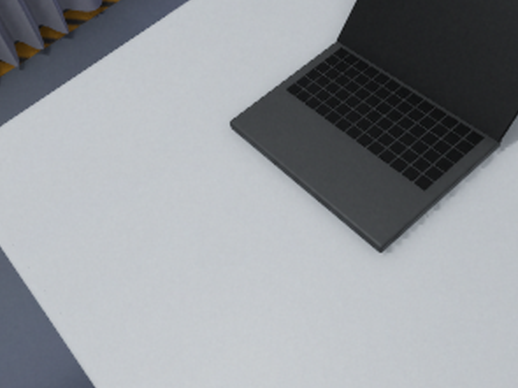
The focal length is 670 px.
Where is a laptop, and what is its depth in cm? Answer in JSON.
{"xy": [353, 129], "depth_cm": 70.6}
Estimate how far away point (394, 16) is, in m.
0.74
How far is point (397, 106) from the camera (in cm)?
71.4
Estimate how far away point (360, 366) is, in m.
0.57
